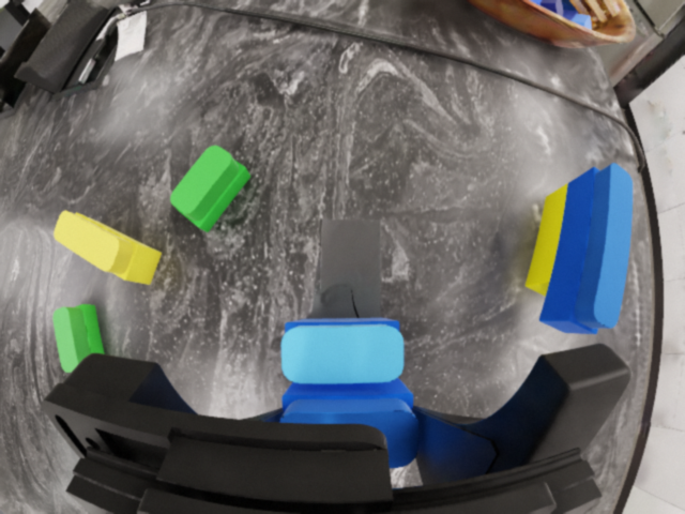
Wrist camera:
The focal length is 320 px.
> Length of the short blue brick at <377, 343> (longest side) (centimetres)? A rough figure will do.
6 centimetres
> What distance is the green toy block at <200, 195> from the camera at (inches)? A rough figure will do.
9 inches
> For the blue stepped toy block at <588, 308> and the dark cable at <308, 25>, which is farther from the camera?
the dark cable
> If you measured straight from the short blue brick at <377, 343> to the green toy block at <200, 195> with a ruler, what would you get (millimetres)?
170 millimetres
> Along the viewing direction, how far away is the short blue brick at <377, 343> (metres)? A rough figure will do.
0.15 metres
